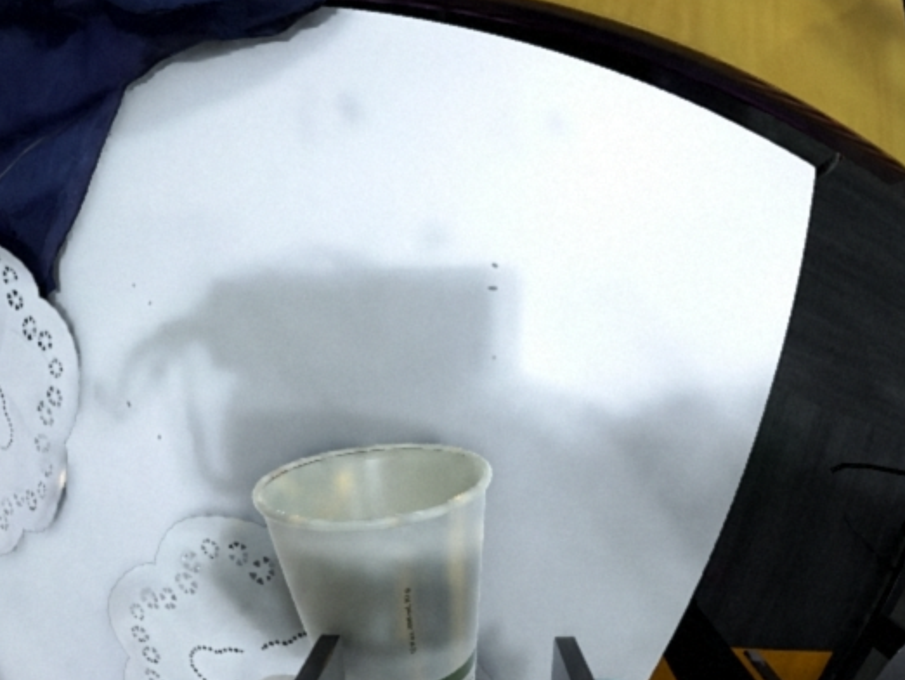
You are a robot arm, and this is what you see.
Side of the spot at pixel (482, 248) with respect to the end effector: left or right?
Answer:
right
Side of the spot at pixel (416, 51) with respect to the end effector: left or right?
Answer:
left
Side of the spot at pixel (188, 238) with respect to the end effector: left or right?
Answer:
left
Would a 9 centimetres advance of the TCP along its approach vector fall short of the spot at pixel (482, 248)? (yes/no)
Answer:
No
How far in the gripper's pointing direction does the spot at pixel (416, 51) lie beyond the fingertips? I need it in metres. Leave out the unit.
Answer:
0.045
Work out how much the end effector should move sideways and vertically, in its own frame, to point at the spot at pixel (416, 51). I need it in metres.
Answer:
left: 0.017; up: 0.263
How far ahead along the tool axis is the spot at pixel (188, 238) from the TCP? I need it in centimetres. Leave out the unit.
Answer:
5.5
